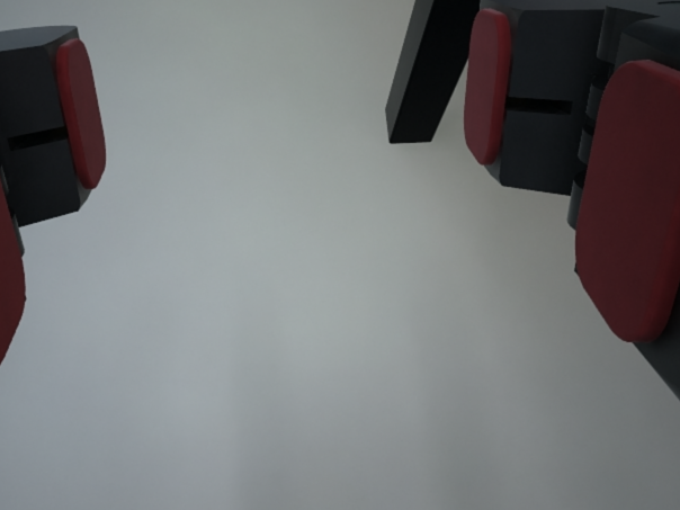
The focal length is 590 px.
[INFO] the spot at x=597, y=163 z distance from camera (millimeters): 93
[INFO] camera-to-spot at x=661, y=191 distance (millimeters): 75
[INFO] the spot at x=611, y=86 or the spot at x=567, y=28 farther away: spot at x=567, y=28
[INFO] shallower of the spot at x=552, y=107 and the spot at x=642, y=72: spot at x=642, y=72
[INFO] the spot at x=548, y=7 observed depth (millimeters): 128
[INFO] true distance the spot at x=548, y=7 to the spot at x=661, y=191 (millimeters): 69
